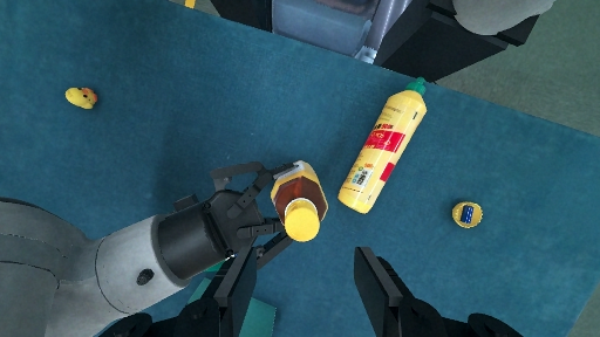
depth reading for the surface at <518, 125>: 343 millimetres
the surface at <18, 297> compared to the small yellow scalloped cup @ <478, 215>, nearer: The surface at <18, 297>
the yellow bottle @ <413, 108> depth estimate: 286 millimetres
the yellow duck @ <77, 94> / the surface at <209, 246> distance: 358 millimetres
